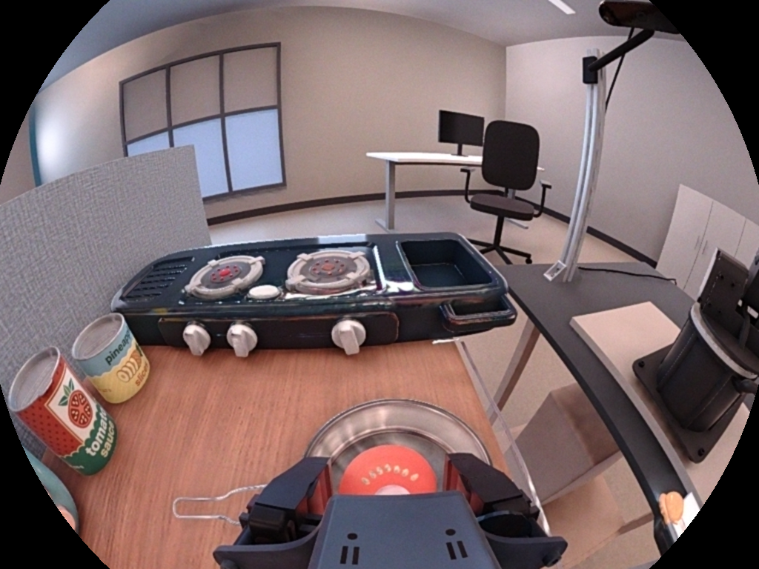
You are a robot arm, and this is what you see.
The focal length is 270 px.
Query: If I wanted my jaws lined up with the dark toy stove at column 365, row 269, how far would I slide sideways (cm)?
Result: 1.8 cm left.
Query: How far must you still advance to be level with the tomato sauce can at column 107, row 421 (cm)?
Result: 1.6 cm.
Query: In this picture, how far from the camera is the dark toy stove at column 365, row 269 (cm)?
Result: 25.2 cm.
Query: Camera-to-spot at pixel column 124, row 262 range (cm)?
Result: 24.9 cm.
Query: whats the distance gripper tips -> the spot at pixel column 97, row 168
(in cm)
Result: 42.0 cm.
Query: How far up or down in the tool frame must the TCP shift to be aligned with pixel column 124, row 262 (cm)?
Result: 13.1 cm up.
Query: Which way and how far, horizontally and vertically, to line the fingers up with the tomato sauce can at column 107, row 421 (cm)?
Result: 21.8 cm left, 2.1 cm down.
